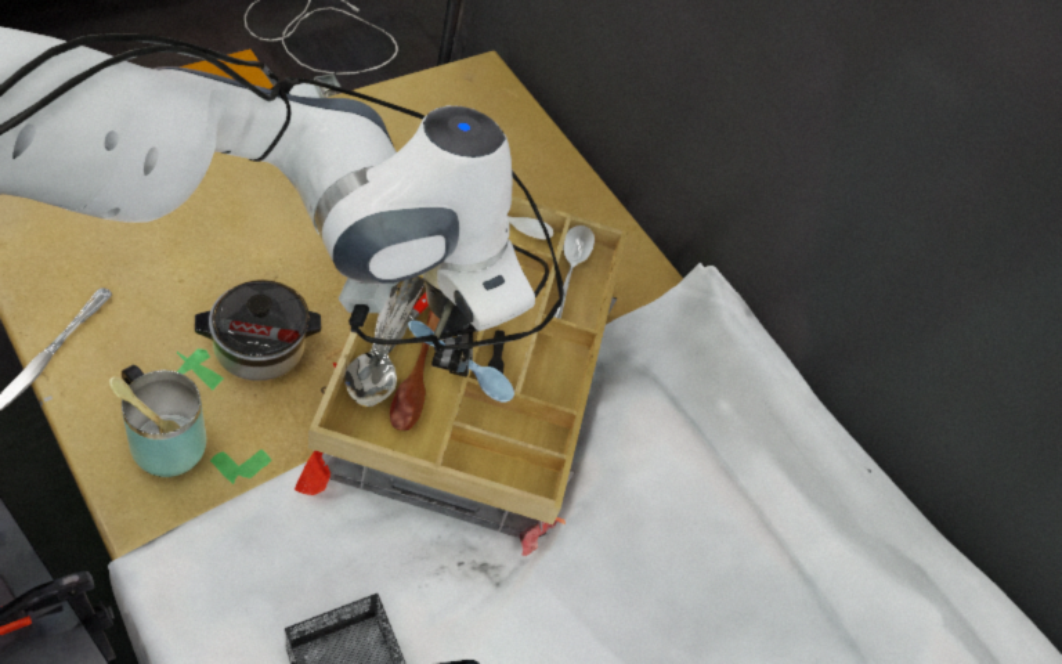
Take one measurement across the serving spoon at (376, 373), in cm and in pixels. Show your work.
Actual span ≈ 5.8 cm
Edge pixels: (345, 373), (394, 373)
Span in pixels = 394 − 345 = 49 px
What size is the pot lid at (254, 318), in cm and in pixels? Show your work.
Actual span ≈ 12.0 cm
Edge pixels: (214, 329), (306, 306)
Span in pixels = √((306 − 214)² + (329 − 306)²) = 95 px
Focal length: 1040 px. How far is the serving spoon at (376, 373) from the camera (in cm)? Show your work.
Distance = focal length × actual span / span in pixels = 1040 × 5.8 / 49 = 123.1 cm
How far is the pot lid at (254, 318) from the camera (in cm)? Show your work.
Distance = focal length × actual span / span in pixels = 1040 × 12.0 / 95 = 131.4 cm
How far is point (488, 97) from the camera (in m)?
1.772
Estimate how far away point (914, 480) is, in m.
1.401
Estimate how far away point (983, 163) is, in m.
1.138
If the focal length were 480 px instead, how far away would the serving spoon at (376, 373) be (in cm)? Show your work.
Distance = focal length × actual span / span in pixels = 480 × 5.8 / 49 = 56.8 cm
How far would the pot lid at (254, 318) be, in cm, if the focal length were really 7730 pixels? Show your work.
Distance = focal length × actual span / span in pixels = 7730 × 12.0 / 95 = 976.4 cm
